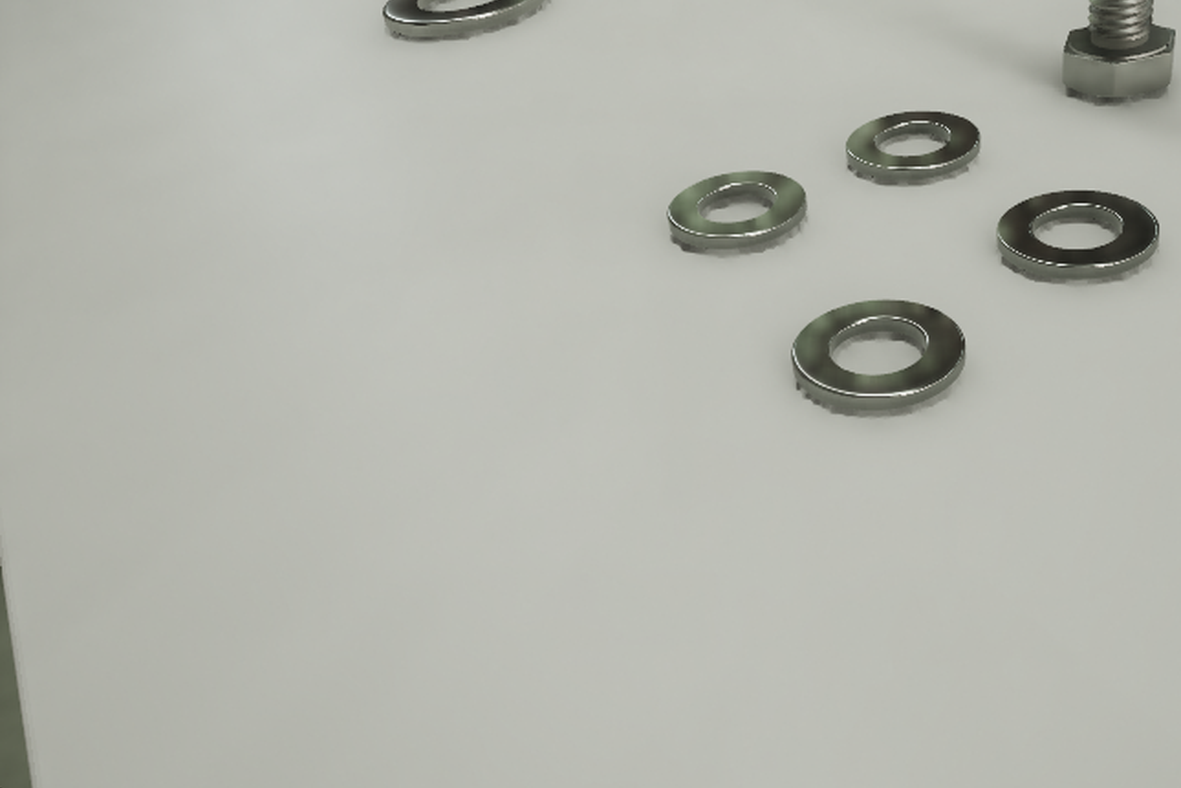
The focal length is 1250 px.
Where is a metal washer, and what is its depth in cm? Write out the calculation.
Position in the image: (958, 149)
Endpoints: (845, 146), (980, 146)
Size in pixels = 980 - 845 = 135 px
True size ≈ 2.0 cm
Depth = focal length * true size / size in pixels = 1250 * 2.0 / 135 = 18.5 cm
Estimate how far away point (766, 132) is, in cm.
20.0
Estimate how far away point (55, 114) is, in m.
0.258
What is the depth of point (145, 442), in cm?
15.3
